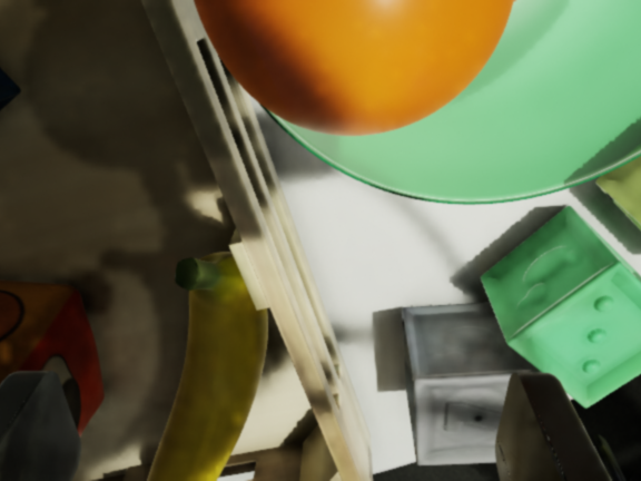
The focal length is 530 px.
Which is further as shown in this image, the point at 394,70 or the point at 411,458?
the point at 411,458

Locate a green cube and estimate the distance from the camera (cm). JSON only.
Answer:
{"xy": [593, 334], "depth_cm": 21.2}

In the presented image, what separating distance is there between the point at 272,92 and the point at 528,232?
17.7cm

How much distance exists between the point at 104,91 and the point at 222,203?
6.7cm

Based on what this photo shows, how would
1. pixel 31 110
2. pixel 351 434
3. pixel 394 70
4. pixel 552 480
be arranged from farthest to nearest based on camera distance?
pixel 351 434
pixel 31 110
pixel 394 70
pixel 552 480

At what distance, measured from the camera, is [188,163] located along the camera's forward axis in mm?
234

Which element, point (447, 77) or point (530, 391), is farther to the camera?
point (447, 77)

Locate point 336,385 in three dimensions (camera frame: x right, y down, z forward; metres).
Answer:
(0.008, 0.070, 0.256)

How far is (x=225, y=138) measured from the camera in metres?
0.179

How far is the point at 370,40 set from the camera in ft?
0.309

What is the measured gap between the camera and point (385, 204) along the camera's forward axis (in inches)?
9.65

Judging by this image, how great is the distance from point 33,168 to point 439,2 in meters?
0.210

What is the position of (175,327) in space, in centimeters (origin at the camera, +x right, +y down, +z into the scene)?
(-7.6, 4.6, 27.9)

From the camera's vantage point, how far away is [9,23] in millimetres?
211

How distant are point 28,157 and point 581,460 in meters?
0.244

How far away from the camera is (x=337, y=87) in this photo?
102 millimetres

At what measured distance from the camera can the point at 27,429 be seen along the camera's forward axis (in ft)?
0.257

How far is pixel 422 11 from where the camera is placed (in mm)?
92
